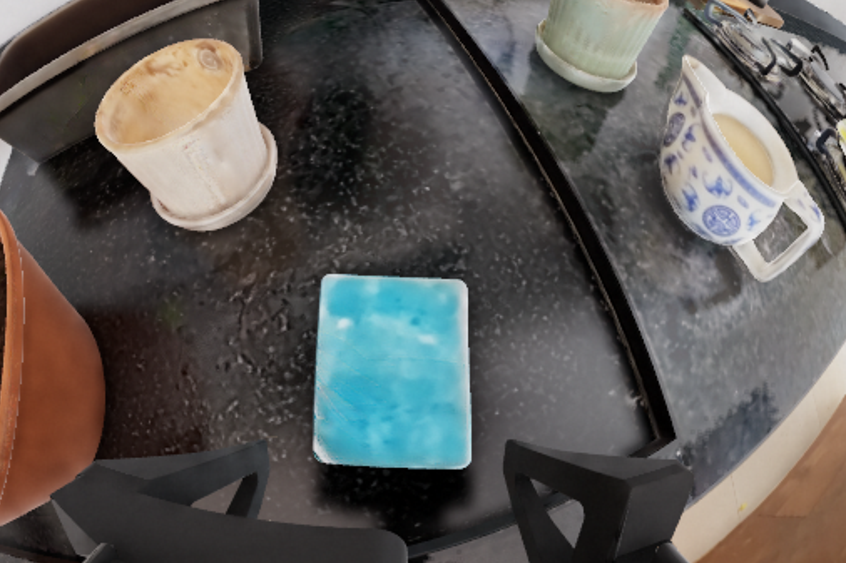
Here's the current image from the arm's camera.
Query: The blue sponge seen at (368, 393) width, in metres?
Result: 0.080 metres or so.
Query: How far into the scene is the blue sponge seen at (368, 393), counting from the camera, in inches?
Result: That's 7.3 inches.
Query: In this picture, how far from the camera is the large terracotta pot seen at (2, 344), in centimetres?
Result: Roughly 13.7 centimetres.
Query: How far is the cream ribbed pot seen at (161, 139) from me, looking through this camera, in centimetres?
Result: Maybe 16.9 centimetres.
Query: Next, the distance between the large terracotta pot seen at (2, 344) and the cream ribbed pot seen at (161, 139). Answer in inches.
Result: About 6.0 inches.
